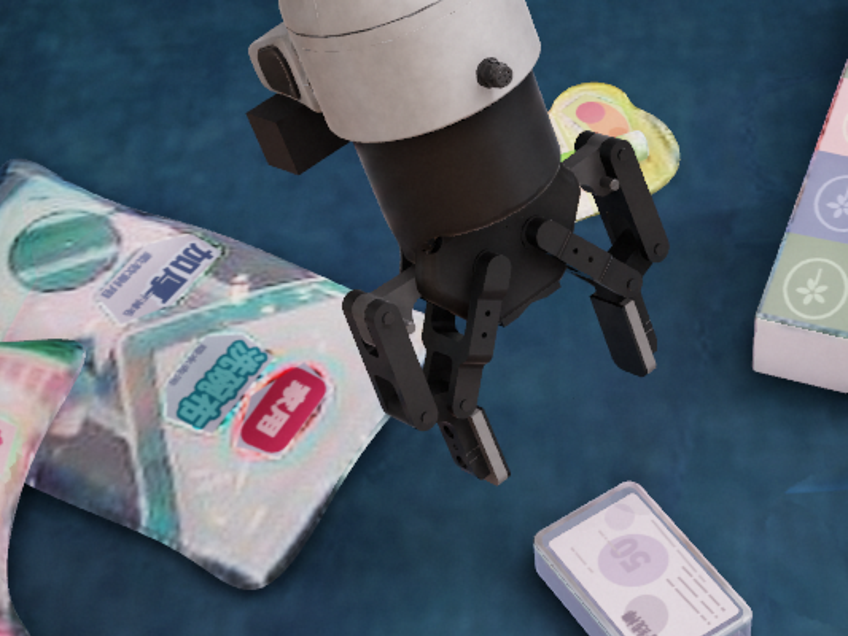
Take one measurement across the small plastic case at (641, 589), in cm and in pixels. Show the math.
Actual span: about 6.1 cm
Opposite edges: (588, 634), (695, 546)
Span in the image = sqrt((695 - 588)^2 + (634 - 546)^2) = 139 px
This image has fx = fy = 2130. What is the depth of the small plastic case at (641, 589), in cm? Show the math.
Depth = focal length * actual span / span in the image = 2130 * 6.1 / 139 = 93.5 cm
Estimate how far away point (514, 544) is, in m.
0.979
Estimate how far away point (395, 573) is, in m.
0.977
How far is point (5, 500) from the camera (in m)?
0.998
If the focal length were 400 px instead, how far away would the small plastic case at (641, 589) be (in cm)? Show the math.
Depth = focal length * actual span / span in the image = 400 * 6.1 / 139 = 17.6 cm
